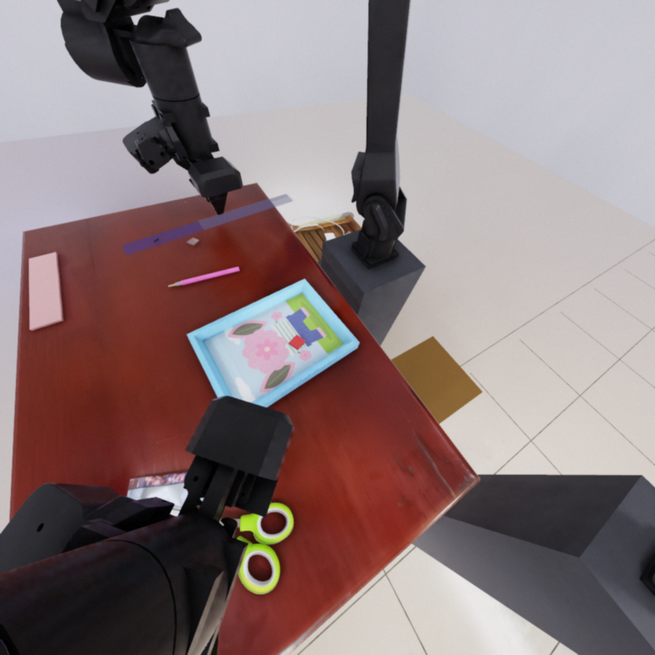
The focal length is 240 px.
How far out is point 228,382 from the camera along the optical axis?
30.1cm

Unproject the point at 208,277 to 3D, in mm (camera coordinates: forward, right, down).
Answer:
(385, -190, -79)

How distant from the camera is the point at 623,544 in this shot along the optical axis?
249 millimetres

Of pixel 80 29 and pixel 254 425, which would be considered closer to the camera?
pixel 254 425

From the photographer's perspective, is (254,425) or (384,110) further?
(384,110)

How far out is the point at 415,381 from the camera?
747mm

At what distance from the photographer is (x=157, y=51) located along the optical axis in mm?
262

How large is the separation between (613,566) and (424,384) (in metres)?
0.51

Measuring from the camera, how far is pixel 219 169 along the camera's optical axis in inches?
12.84

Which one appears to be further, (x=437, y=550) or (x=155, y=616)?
(x=437, y=550)

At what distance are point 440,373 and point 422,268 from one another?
451 mm

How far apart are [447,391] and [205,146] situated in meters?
0.81

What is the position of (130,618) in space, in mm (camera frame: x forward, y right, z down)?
(61, -50, 74)

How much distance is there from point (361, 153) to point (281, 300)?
23.8cm

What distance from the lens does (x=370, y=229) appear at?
0.36 metres

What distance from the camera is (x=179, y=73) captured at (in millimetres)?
282

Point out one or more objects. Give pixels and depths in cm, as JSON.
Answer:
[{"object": "pink card", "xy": [40, 280], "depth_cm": 36.0}, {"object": "green handled scissors", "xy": [251, 526], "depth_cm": 22.7}, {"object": "clear purple ruler", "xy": [186, 229], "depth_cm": 44.3}]

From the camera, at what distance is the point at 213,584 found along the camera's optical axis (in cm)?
8.7
